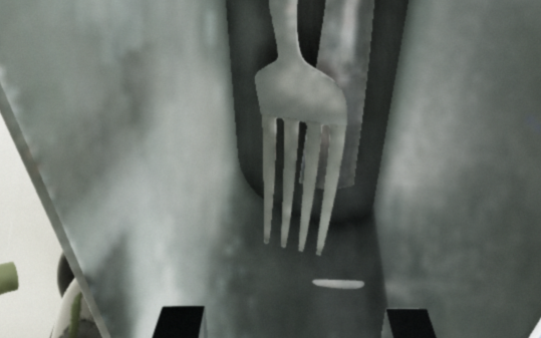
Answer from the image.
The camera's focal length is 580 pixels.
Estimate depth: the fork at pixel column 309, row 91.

approx. 16.9 cm

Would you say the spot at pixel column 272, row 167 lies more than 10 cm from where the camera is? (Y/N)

Y

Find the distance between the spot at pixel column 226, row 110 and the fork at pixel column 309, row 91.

approx. 2.6 cm

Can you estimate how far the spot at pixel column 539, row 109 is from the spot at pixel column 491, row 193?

approx. 2.3 cm

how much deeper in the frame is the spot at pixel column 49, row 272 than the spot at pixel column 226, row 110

approx. 19.5 cm

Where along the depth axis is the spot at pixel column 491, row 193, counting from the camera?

approx. 10.1 cm

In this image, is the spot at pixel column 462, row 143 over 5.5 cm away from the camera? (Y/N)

Y

